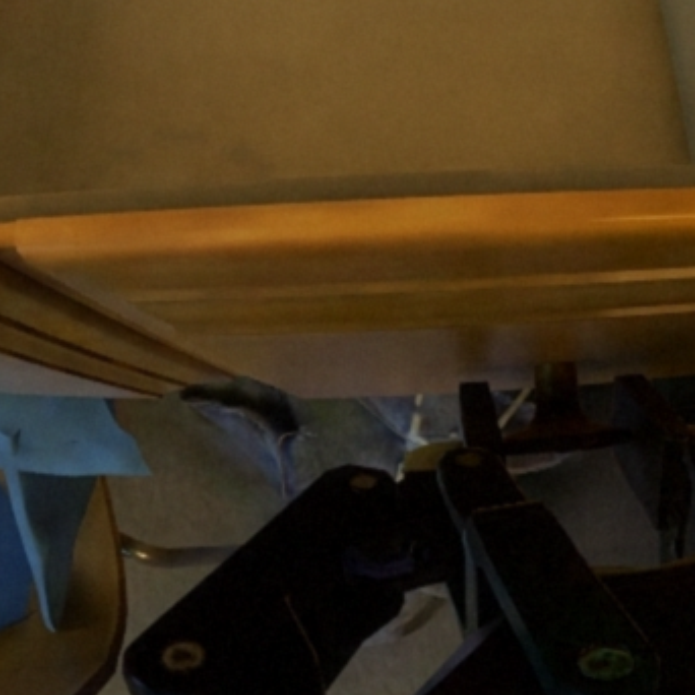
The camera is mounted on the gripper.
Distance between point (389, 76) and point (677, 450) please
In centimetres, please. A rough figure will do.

~16 centimetres

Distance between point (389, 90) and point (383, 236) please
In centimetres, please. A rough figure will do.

~16 centimetres

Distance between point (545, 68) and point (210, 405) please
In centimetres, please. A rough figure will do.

~61 centimetres

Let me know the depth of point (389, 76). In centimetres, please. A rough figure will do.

~23 centimetres

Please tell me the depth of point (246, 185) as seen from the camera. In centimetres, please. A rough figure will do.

~11 centimetres

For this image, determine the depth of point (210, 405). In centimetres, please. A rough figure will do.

~78 centimetres

